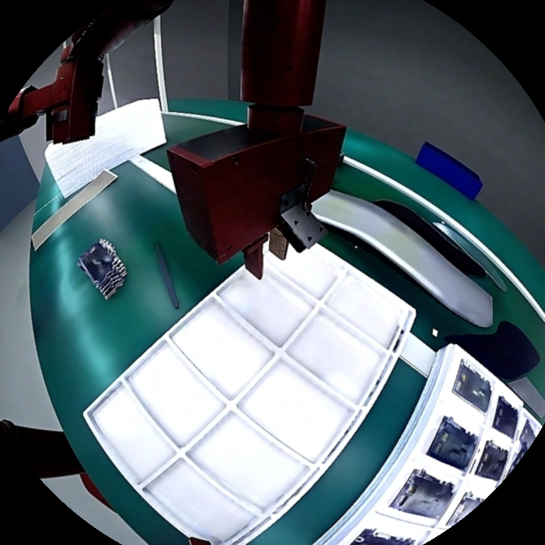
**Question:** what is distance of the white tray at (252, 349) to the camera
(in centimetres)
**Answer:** 23 cm

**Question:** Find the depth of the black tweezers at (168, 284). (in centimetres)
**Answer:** 28 cm

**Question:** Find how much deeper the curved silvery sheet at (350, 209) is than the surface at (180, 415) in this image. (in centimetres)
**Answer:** 20 cm

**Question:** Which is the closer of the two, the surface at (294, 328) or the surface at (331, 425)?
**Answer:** the surface at (331, 425)

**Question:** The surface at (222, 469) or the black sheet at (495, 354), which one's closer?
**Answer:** the surface at (222, 469)

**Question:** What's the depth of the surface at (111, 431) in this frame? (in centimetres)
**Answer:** 15 cm

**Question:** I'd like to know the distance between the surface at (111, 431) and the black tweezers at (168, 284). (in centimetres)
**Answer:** 21 cm

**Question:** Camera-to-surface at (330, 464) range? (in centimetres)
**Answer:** 16 cm

